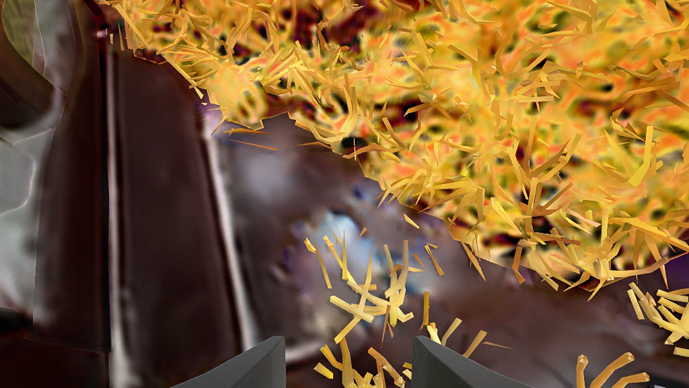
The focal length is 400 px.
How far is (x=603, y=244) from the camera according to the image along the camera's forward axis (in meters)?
0.124

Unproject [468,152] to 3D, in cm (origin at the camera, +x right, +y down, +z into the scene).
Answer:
(4.3, -1.4, 13.9)

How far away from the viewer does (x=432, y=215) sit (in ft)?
0.479

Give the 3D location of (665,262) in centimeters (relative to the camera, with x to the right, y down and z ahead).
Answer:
(8.9, 1.9, 11.0)

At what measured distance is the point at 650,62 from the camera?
0.404 ft

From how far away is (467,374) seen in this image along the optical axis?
60mm

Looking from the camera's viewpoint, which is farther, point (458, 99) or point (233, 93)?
point (233, 93)

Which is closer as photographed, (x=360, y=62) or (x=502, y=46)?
(x=502, y=46)

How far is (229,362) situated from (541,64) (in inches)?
5.26

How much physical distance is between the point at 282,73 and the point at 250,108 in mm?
21

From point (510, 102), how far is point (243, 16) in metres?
0.121

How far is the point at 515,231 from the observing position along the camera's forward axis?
13.4 cm

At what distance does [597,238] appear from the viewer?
5.15 inches

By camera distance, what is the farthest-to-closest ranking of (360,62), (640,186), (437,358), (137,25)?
(137,25) → (360,62) → (640,186) → (437,358)

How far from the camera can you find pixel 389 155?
143 mm

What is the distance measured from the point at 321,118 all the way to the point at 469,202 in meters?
0.070

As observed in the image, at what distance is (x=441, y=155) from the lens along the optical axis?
0.142m
